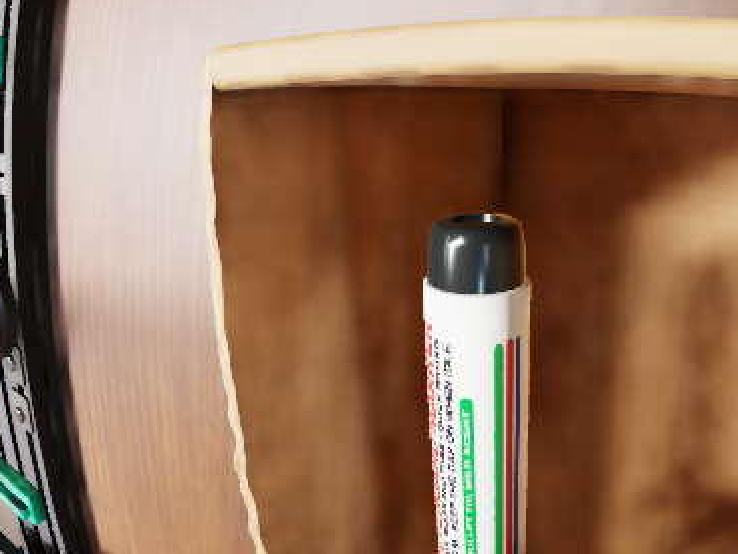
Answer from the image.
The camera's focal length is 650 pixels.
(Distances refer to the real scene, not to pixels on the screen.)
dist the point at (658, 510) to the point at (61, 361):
10.8 inches
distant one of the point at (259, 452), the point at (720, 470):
The point at (720, 470)
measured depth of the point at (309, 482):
4.1 inches
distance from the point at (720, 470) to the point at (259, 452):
5.0 inches
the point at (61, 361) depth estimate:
11.9 inches
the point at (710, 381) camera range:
5.8 inches
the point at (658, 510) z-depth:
6.4 inches
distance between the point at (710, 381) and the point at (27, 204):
11.0 inches
